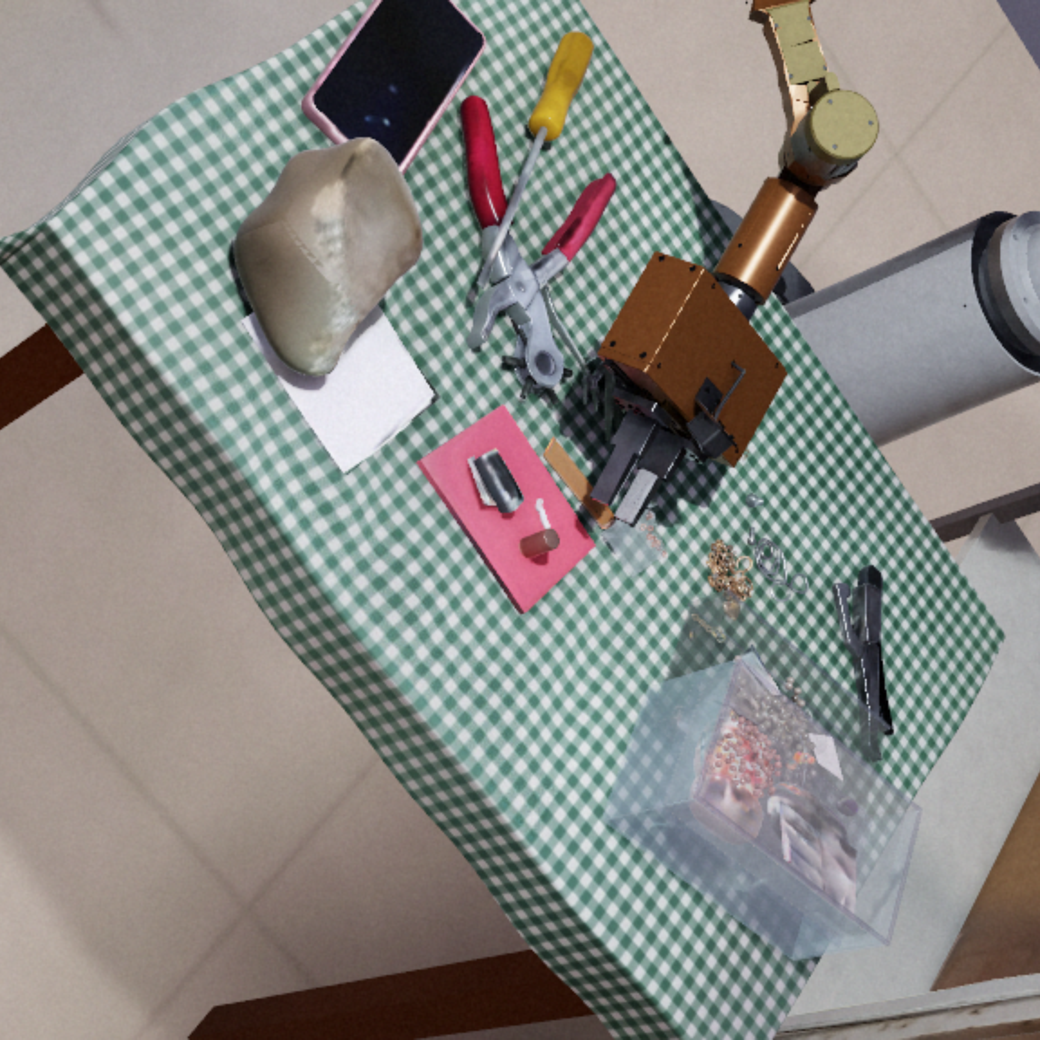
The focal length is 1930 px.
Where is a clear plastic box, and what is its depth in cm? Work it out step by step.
Position in the image: (820, 860)
Endpoints: (646, 690), (906, 882)
Apparent size = √((906 - 646)² + (882 - 690)²) = 323 px
Real size ≈ 22.7 cm
Distance from the camera = focal length · real size / apparent size = 1930 · 22.7 / 323 = 135.6 cm
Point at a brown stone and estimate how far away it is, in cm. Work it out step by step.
Position in the image: (352, 244)
Endpoints: (261, 328), (393, 159)
Apparent size = √((393 - 261)² + (328 - 159)²) = 214 px
Real size ≈ 13.5 cm
Distance from the camera = focal length · real size / apparent size = 1930 · 13.5 / 214 = 121.8 cm
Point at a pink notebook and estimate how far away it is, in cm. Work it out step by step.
Position in the image: (452, 464)
Endpoints: (459, 433), (558, 581)
Apparent size = √((558 - 459)² + (581 - 433)²) = 178 px
Real size ≈ 12.2 cm
Distance from the camera = focal length · real size / apparent size = 1930 · 12.2 / 178 = 132.3 cm
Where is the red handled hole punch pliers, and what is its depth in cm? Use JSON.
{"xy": [508, 298], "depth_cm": 135.0}
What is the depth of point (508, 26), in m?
1.454
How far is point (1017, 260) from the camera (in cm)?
171.9
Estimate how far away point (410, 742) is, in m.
1.250
